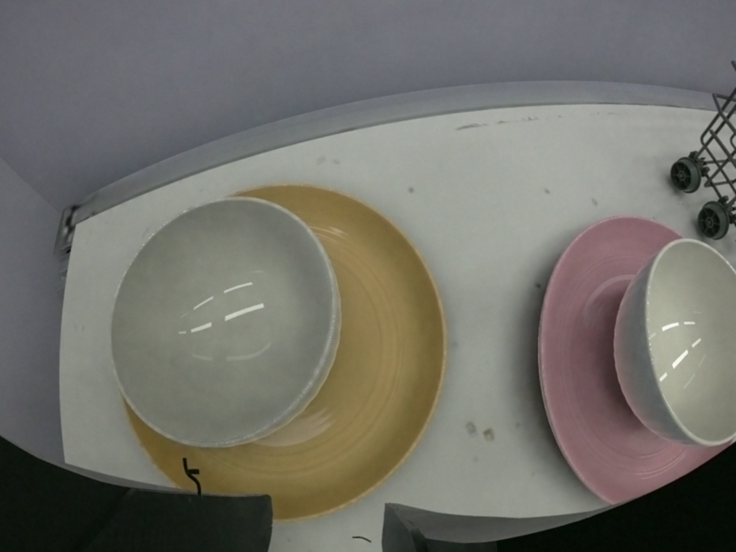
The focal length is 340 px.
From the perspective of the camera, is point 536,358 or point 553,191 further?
point 553,191

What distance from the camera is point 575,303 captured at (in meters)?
0.193

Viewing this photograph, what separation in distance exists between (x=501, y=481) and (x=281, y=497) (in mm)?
121

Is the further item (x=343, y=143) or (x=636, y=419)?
(x=343, y=143)

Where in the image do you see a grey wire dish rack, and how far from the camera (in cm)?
[690, 169], 20.3 cm

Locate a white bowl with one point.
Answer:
(245, 360)

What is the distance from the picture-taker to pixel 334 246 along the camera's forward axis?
21.7 centimetres

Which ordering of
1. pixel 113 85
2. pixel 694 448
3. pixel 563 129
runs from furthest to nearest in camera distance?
pixel 563 129, pixel 113 85, pixel 694 448

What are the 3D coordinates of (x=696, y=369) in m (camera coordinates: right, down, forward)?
(0.221, 0.063, 0.150)

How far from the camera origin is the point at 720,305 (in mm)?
142

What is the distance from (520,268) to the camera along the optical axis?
0.690ft

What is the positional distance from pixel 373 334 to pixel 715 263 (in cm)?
22.7

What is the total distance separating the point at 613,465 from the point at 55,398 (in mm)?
452

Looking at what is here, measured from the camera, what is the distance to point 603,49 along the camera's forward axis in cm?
26.4

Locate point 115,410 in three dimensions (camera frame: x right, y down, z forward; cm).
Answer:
(-17.7, 9.4, 18.3)

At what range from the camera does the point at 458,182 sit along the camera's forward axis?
240 millimetres

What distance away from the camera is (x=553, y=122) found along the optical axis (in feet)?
0.875

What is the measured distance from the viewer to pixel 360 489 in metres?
0.142

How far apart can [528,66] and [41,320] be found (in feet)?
1.815
